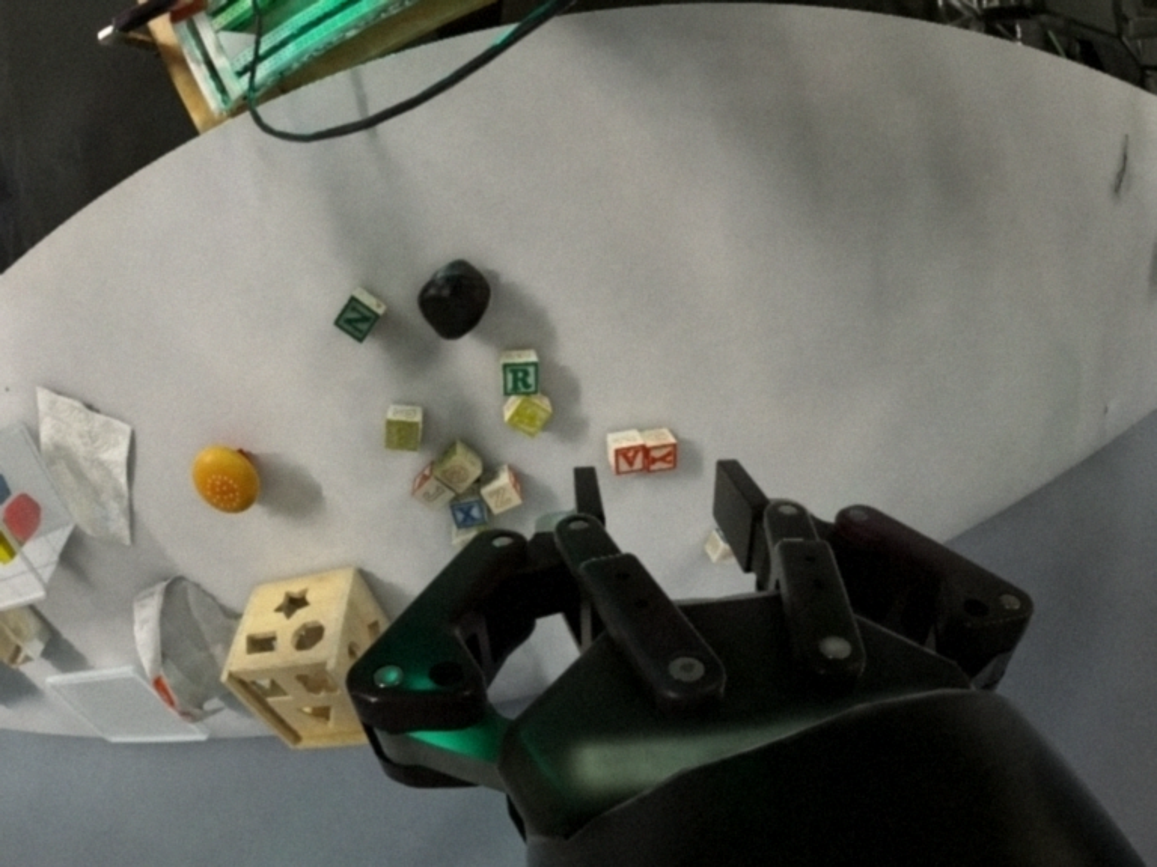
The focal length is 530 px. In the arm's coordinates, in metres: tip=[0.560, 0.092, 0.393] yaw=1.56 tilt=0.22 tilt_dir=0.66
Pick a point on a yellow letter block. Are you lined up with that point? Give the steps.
Yellow letter block: pixel (526, 416)
Where the gripper would land: (546, 292)
Gap right in the picture ≈ -0.026 m
Gap up in the picture ≈ -0.098 m
Picture right, in the arm's axes = (cos(yaw), sin(yaw)) = (cos(1.56), sin(1.56)) = (0.011, 1.000)
Picture up, in the arm's axes = (-sin(yaw), cos(yaw)) = (-1.000, 0.011)
Move = gap right · picture right + gap up · picture up = -0.026 · (0.011, 1.000) + (-0.098) · (-1.000, 0.011) = (0.098, -0.027) m
New position = tip + move = (0.560, 0.092) + (0.098, -0.027) = (0.658, 0.065) m
Distance to move = √(0.098² + (-0.027)²) = 0.102 m
Lined up (within 0.02 m)? 0.102 ≥ 0.02, so no
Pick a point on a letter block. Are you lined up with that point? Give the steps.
Letter block: pixel (422, 485)
Where the gripper would land: (546, 292)
Gap right in the picture ≈ -0.126 m
Gap up in the picture ≈ -0.156 m
Picture right, in the arm's axes = (cos(yaw), sin(yaw)) = (cos(1.56), sin(1.56)) = (0.011, 1.000)
Picture up, in the arm's axes = (-sin(yaw), cos(yaw)) = (-1.000, 0.011)
Move = gap right · picture right + gap up · picture up = -0.126 · (0.011, 1.000) + (-0.156) · (-1.000, 0.011) = (0.155, -0.128) m
New position = tip + move = (0.560, 0.092) + (0.155, -0.128) = (0.715, -0.036) m
Distance to move = √(0.155² + (-0.128)²) = 0.201 m
Lined up (within 0.02 m)? 0.201 ≥ 0.02, so no
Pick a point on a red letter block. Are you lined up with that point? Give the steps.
Red letter block: pixel (624, 452)
Where the gripper would land: (546, 292)
Gap right in the picture ≈ 0.061 m
Gap up in the picture ≈ -0.146 m
Picture right, in the arm's axes = (cos(yaw), sin(yaw)) = (cos(1.56), sin(1.56)) = (0.011, 1.000)
Picture up, in the arm's axes = (-sin(yaw), cos(yaw)) = (-1.000, 0.011)
Move = gap right · picture right + gap up · picture up = 0.061 · (0.011, 1.000) + (-0.146) · (-1.000, 0.011) = (0.147, 0.059) m
New position = tip + move = (0.560, 0.092) + (0.147, 0.059) = (0.707, 0.151) m
Distance to move = √(0.147² + 0.059²) = 0.158 m
Lined up (within 0.02 m)? 0.158 ≥ 0.02, so no
